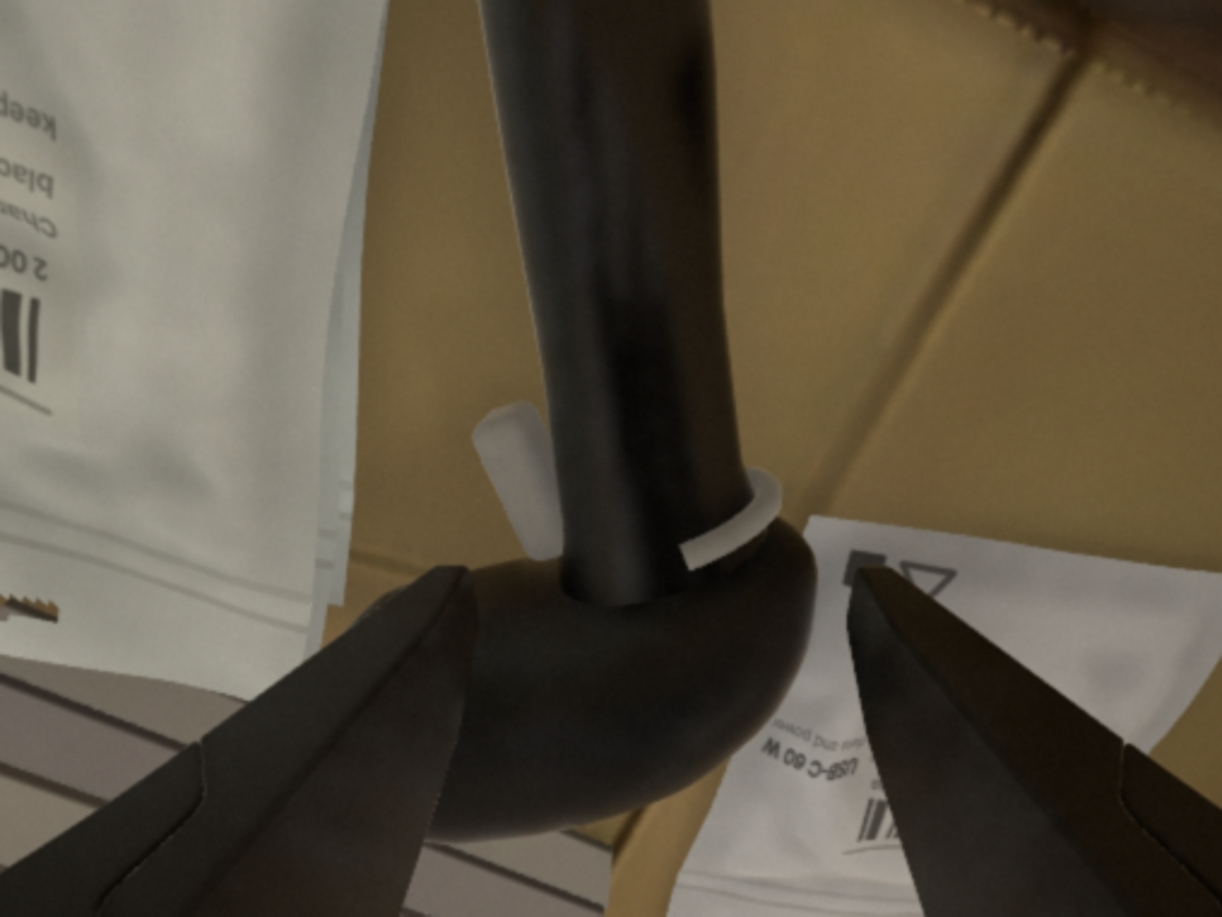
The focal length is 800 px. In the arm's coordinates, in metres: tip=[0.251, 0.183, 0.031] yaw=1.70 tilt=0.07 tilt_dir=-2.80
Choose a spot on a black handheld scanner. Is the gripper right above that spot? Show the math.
Black handheld scanner: pixel (648, 480)
Where the gripper would land: (665, 456)
Error right in the picture ≈ -0.002 m
Error up in the picture ≈ -0.004 m
Picture right, in the arm's axes = (cos(yaw), sin(yaw)) = (cos(1.70), sin(1.70)) = (-0.129, 0.992)
Picture up, in the arm's axes = (-sin(yaw), cos(yaw)) = (-0.992, -0.129)
Move = error right · picture right + error up · picture up = -0.002 · (-0.129, 0.992) + (-0.004) · (-0.992, -0.129) = (0.004, -0.001) m
New position = tip + move = (0.251, 0.183) + (0.004, -0.001) = (0.255, 0.182) m
Distance to move = √(0.004² + (-0.001)²) = 0.004 m
Lined up (within 0.02 m)? 0.004 < 0.02, so yes
